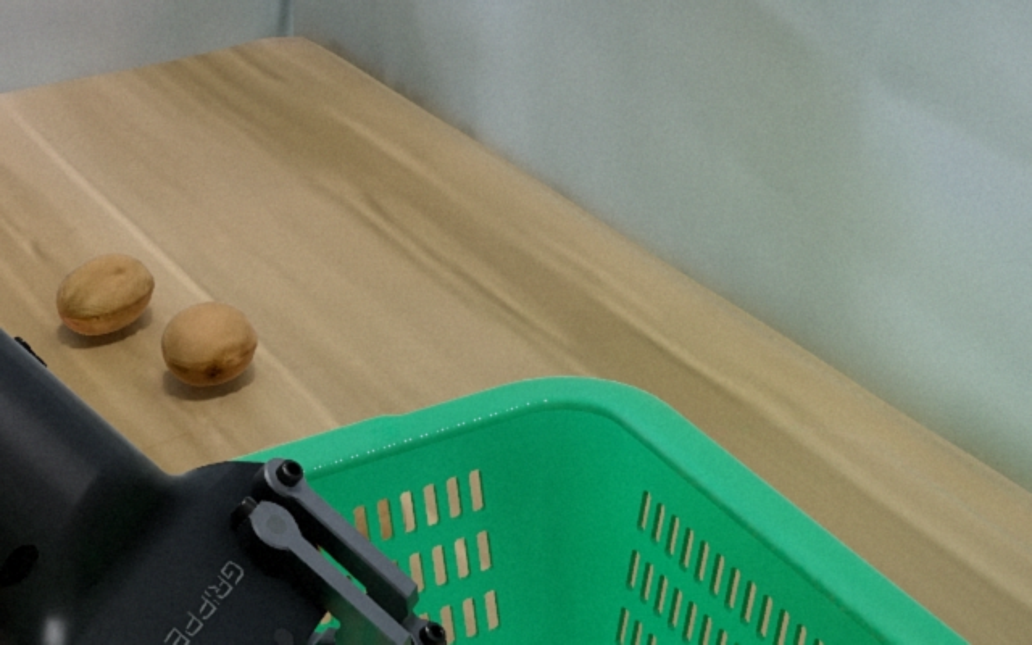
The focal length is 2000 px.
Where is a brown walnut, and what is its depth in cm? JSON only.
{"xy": [121, 291], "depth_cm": 77.9}
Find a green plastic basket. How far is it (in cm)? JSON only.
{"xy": [560, 558], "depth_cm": 54.9}
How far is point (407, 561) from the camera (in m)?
0.529
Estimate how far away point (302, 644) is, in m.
0.396
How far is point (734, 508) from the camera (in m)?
0.489
